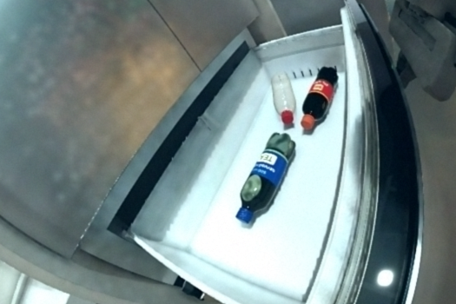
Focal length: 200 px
**Would the drink container @ column 272, row 158 go between two walls 0.091 m apart? Yes or no?**
Yes.

